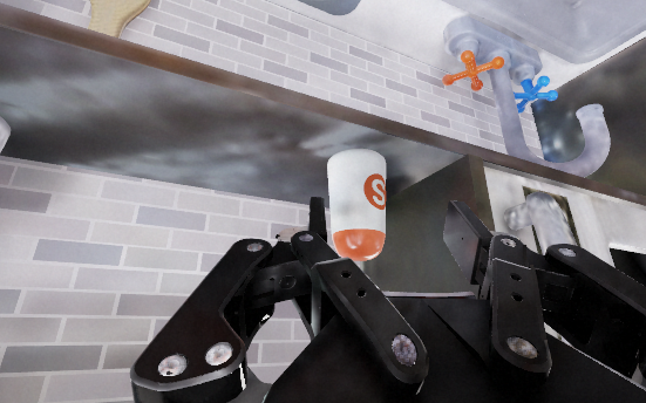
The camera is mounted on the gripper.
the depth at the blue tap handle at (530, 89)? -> About 38.0 cm.
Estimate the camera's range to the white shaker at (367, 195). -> About 18.5 cm.
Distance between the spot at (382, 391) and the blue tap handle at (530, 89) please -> About 41.4 cm.
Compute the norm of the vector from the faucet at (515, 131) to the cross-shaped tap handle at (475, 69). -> About 7.4 cm.
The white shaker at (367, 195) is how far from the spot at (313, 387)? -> About 12.2 cm.
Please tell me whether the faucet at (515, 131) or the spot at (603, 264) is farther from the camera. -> The faucet at (515, 131).
